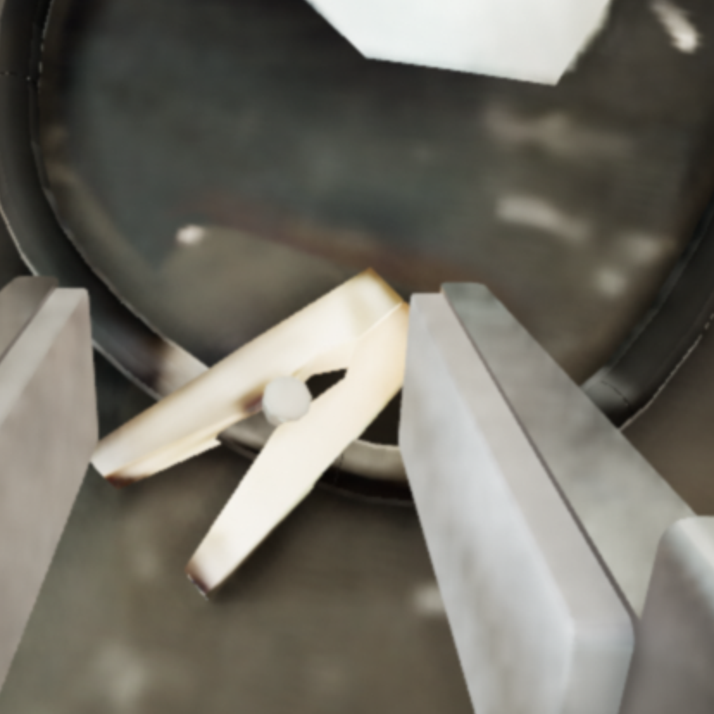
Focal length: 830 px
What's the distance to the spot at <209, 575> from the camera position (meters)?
The camera is 0.088 m from the spot at <209, 575>.

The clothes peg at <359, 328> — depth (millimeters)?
Maybe 99 mm.

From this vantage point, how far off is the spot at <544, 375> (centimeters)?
Close to 6.5 cm.

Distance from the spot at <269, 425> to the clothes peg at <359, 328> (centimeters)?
I get 1.6 cm.

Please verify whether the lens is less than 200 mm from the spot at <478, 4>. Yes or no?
Yes

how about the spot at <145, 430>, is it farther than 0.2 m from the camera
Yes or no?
No

